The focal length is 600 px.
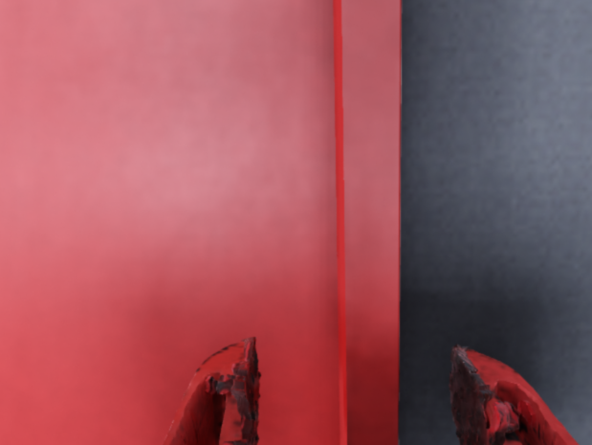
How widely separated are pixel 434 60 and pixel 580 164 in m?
0.037

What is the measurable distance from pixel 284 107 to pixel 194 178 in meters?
0.023

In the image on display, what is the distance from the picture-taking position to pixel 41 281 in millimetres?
127

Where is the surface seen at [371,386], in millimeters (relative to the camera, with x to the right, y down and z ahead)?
(11, 25, 92)

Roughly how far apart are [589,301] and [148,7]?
0.359 feet

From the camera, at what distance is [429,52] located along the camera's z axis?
116 mm

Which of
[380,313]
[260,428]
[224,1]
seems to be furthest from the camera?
[260,428]

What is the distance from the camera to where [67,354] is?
0.132 m

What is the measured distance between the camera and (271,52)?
11.3cm

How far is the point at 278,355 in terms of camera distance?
13.0 cm

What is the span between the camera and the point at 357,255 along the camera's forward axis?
8.7 cm

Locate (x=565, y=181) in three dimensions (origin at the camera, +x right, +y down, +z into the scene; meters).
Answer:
(0.056, -0.009, 0.122)

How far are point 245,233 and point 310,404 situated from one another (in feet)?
0.134

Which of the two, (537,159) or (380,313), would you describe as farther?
(537,159)

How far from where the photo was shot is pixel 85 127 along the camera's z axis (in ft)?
0.387

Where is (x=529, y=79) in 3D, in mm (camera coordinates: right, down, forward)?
(47, -28, 117)

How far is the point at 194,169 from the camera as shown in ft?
0.392

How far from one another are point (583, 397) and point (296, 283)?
0.229 feet

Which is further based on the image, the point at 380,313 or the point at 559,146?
the point at 559,146

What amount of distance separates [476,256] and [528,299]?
0.59 inches

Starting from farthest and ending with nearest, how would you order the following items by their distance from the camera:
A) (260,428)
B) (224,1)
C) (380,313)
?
1. (260,428)
2. (224,1)
3. (380,313)

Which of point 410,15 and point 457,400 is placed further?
point 410,15

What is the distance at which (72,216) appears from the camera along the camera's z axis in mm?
123
